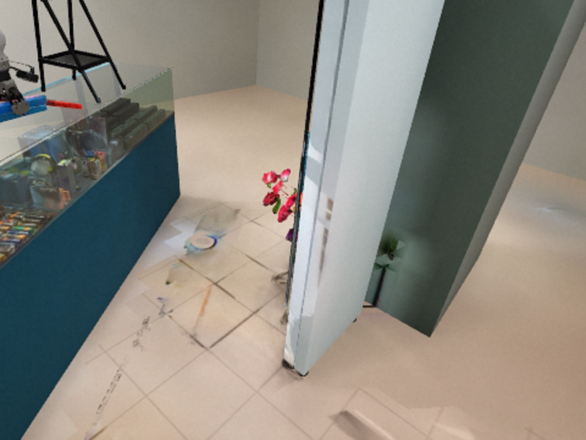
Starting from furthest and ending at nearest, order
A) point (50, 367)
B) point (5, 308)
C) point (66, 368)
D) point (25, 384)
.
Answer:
1. point (66, 368)
2. point (50, 367)
3. point (25, 384)
4. point (5, 308)

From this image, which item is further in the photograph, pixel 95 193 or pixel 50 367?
pixel 95 193

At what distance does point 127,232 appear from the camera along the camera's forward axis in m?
1.956

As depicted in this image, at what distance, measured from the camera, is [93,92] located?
1.570 meters

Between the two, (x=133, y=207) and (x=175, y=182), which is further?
(x=175, y=182)

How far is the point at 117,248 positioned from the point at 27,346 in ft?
2.207

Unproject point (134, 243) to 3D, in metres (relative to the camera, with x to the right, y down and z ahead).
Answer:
(-0.958, 0.133, 2.066)

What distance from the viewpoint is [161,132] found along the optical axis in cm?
229.1

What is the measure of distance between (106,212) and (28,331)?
0.622 m

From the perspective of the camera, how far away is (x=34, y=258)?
1245mm

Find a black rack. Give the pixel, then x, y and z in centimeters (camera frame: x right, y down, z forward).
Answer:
(82, 61), at (-101.5, -72.1, 166.3)

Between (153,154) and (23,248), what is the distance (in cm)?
111.6

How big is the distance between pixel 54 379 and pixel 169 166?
1.448 m

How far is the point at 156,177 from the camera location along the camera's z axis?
229.1cm

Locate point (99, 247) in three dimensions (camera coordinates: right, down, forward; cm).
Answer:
(-94.2, 12.5, 167.6)

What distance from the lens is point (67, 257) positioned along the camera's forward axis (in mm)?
1437

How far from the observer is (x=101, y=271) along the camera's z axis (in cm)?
172.4

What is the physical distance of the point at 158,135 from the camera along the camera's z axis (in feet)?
7.334
